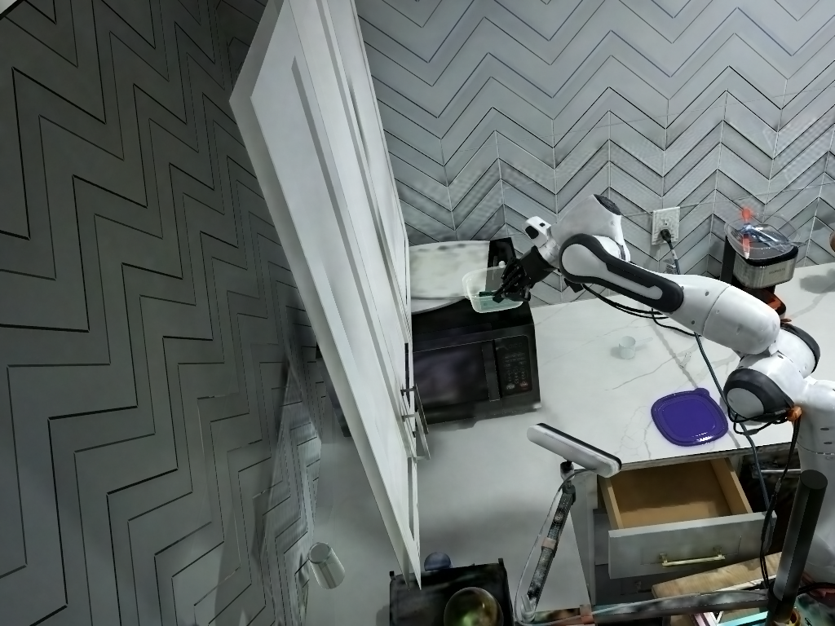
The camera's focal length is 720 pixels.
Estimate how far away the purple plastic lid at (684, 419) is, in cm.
193.8
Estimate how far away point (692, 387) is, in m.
1.96
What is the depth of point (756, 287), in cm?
195.7
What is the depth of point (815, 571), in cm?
148.4
